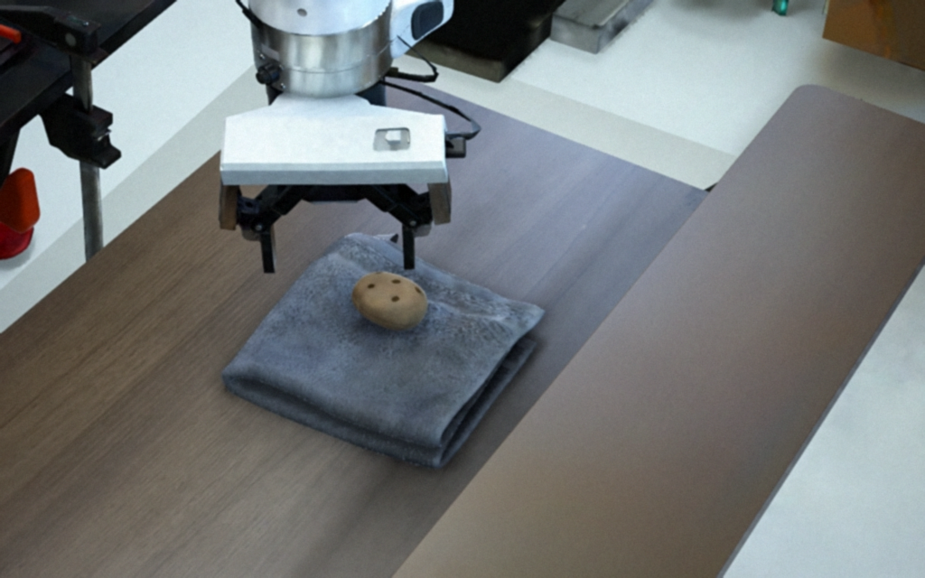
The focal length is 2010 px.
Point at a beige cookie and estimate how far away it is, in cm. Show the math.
Position in the image: (392, 308)
Edge pixels: (356, 283), (423, 316)
Size in pixels = √((423 − 356)² + (316 − 283)²) = 75 px
True size ≈ 5.1 cm
Distance from the camera = focal length × true size ÷ size in pixels = 2010 × 5.1 ÷ 75 = 136.7 cm
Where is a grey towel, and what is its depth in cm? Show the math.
Position in the image: (314, 327)
Edge pixels: (281, 297), (490, 405)
Size in pixels = √((490 − 281)² + (405 − 297)²) = 235 px
True size ≈ 16.7 cm
Distance from the camera = focal length × true size ÷ size in pixels = 2010 × 16.7 ÷ 235 = 142.8 cm
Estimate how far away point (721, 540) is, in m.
1.11
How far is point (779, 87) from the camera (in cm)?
295.9
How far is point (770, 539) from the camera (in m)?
2.26
